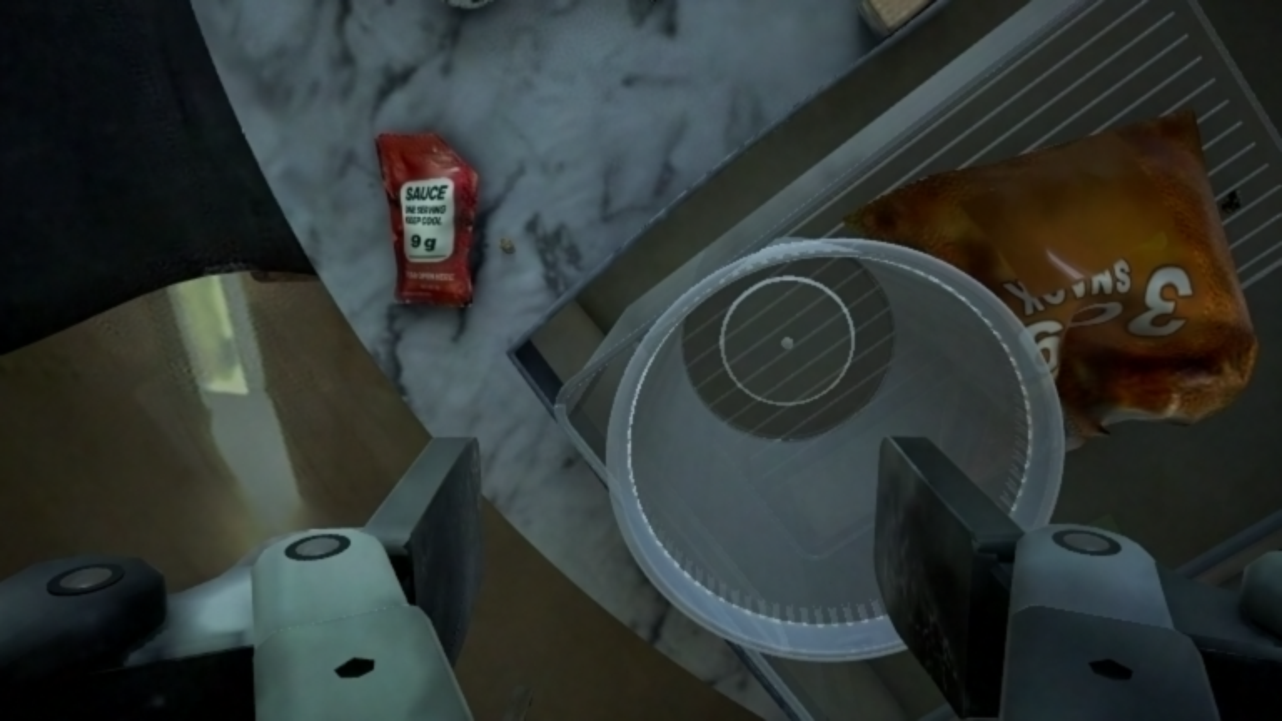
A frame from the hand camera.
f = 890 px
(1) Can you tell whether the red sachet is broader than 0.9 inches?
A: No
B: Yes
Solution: B
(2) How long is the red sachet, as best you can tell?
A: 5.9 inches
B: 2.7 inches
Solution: B
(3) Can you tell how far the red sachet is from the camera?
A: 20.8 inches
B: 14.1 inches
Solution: B
